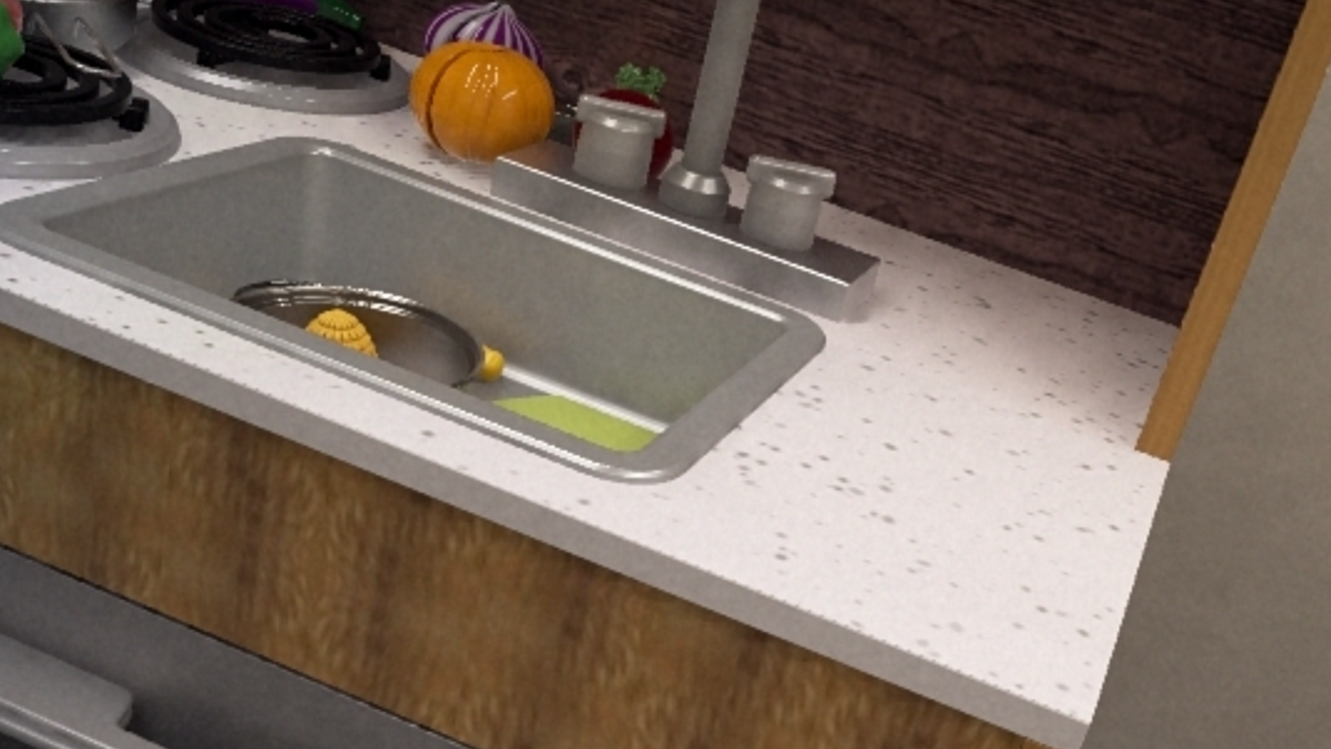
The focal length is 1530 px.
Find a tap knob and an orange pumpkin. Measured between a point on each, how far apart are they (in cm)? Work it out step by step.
Tap knob: at (615, 165), depth: about 65.4 cm
Orange pumpkin: at (478, 90), depth: about 66.6 cm
Gap in the image plane: about 7.1 cm
Depth gap = 66.6 - 65.4 = 1.2 cm
Total distance = sqrt(gap in the image plane^2 + depth gap^2) = sqrt(7.1^2 + 1.2^2) = 7.2 cm
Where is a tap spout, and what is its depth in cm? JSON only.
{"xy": [697, 190], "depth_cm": 64.8}
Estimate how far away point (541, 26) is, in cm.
80.9
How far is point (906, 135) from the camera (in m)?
0.774
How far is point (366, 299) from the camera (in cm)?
59.3
